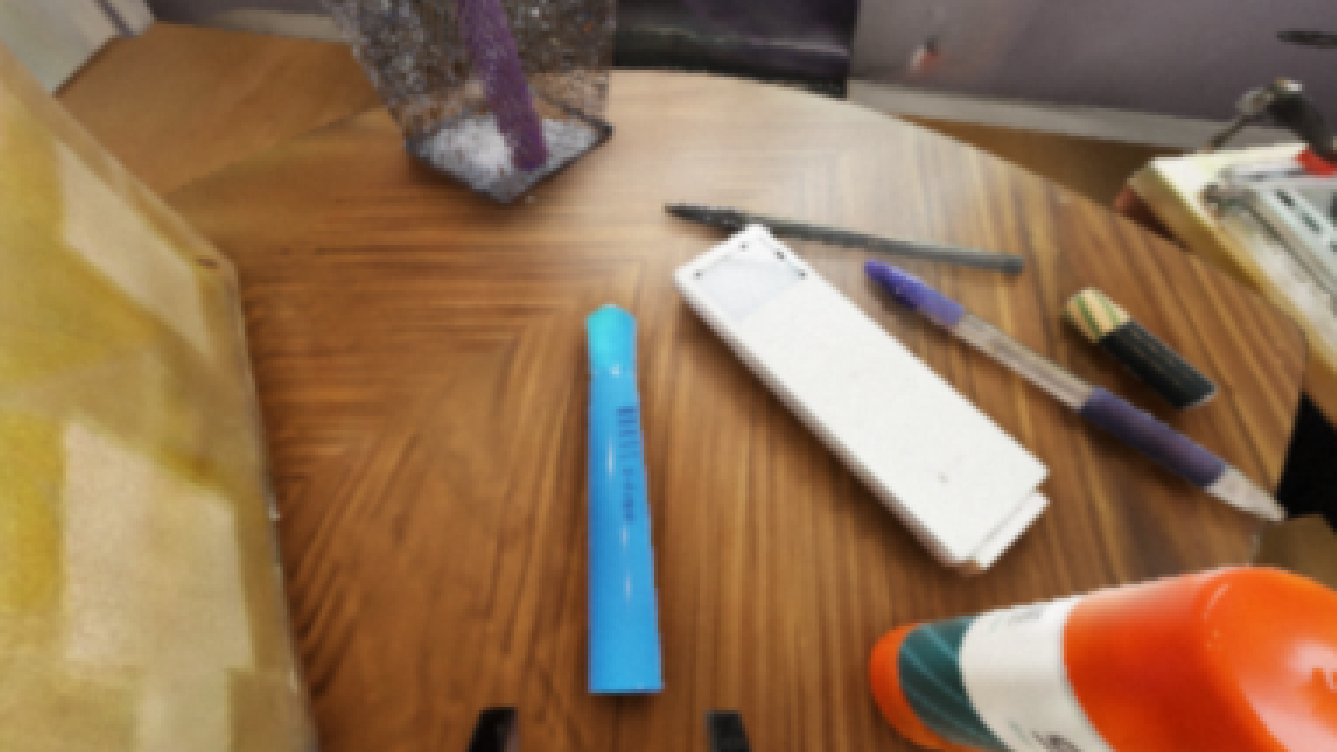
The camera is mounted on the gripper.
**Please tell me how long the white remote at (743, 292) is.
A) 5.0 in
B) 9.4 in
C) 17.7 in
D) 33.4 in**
A

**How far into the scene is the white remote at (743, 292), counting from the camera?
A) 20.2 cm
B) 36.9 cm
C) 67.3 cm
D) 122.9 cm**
A

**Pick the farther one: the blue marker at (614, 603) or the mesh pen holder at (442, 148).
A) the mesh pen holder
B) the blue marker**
A

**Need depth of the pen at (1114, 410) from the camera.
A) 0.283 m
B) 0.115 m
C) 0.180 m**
C

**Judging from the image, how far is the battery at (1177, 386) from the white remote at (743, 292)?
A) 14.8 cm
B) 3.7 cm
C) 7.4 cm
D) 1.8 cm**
A

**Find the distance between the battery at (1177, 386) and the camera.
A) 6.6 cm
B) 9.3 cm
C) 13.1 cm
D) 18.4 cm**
D

